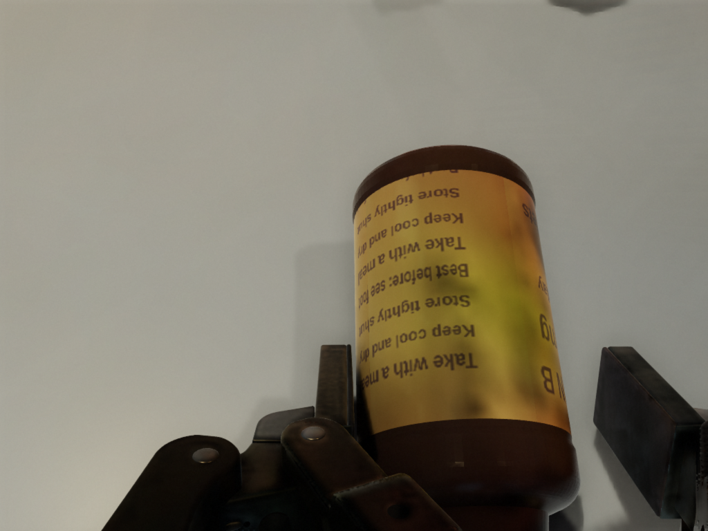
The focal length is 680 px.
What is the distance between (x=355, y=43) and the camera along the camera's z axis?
249 mm

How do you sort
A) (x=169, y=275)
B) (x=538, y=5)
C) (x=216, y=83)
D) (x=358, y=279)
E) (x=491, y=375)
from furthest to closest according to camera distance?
(x=538, y=5) → (x=216, y=83) → (x=169, y=275) → (x=358, y=279) → (x=491, y=375)

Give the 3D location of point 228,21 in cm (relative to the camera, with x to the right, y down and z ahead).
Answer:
(-4.6, -9.0, 25.1)

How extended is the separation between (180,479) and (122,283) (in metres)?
0.107

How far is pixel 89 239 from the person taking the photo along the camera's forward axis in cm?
20.6

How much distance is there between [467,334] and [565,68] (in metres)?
0.144

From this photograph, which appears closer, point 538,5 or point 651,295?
point 651,295

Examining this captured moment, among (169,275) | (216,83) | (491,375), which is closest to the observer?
(491,375)

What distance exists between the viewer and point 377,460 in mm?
141

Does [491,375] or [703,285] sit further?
[703,285]

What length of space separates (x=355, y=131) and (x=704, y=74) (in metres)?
0.131

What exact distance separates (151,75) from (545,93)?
0.139 meters

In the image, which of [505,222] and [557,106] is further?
[557,106]

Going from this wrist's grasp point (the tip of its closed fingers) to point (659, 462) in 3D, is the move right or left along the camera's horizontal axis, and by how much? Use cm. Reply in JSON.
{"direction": "right", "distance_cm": 3.1}

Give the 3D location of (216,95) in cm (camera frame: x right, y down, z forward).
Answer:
(-4.8, -5.9, 23.5)

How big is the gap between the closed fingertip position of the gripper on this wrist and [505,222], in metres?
0.039

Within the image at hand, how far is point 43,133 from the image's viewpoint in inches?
8.83

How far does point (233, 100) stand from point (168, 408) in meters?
0.108

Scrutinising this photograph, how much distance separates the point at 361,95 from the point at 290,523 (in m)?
0.161

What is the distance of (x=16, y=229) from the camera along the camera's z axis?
0.680 ft

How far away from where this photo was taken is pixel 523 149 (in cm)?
22.8

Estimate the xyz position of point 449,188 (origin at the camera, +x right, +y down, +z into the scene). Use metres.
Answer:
(0.022, -0.018, 0.160)

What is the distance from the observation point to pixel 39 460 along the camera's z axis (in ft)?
0.577

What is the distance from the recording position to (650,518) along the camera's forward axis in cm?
17.4

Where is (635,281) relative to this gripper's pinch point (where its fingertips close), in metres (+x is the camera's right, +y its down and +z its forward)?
(0.056, -0.022, 0.036)

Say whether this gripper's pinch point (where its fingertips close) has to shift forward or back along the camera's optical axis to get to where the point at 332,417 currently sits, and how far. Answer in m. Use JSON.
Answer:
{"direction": "back", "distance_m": 0.041}

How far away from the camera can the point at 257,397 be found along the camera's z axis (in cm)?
18.6
